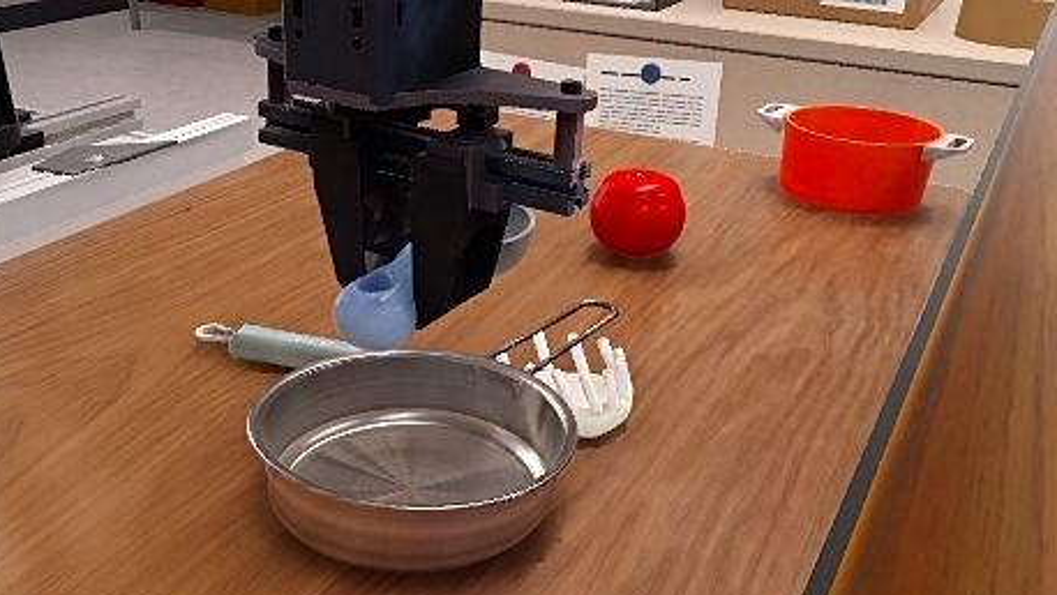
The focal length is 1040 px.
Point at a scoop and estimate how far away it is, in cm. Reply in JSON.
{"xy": [356, 312], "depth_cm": 27.4}
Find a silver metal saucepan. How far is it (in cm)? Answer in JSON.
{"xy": [351, 430], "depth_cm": 35.4}
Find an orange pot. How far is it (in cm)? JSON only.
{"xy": [859, 162], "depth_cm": 55.5}
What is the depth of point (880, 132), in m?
0.62
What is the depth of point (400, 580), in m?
0.29
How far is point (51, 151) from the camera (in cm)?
61.6
